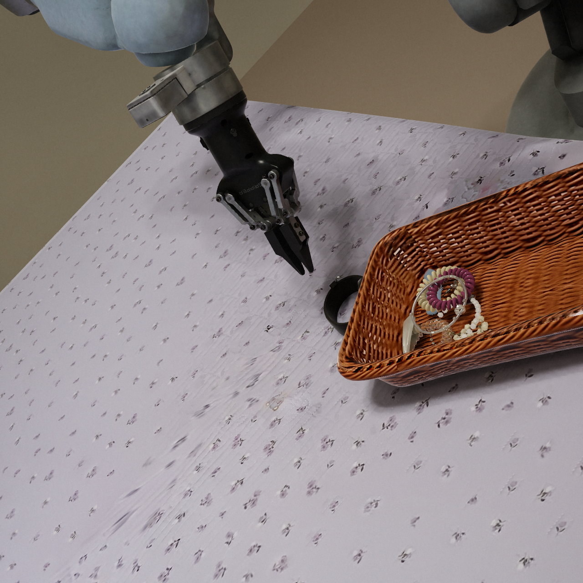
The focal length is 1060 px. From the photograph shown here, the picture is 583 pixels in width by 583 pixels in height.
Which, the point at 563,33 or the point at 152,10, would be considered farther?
the point at 563,33

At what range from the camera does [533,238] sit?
102.3 cm

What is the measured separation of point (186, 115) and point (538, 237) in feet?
1.185

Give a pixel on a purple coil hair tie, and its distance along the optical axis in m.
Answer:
(442, 305), 1.015 m

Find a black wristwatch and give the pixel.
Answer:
[331, 309]

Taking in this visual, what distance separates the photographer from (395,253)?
110.2cm

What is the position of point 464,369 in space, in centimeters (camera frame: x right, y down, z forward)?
(15.9, 7.1, 97.3)

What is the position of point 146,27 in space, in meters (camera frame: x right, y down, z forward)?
(-0.137, -0.250, 1.005)

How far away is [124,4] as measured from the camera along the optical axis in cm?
100.6

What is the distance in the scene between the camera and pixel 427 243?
1.087 m

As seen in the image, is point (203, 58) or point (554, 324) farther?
point (203, 58)

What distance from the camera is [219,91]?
1034 millimetres

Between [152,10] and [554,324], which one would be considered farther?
[152,10]

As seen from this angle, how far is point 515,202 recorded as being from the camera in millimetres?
1015

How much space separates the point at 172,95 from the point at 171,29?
6.4 centimetres

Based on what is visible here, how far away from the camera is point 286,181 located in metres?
1.071

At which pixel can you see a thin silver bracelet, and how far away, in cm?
(462, 311), 99.9 cm

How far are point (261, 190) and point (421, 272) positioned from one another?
18.7 centimetres

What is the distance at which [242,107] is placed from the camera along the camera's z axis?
3.466 feet

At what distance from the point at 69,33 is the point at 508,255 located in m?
0.526
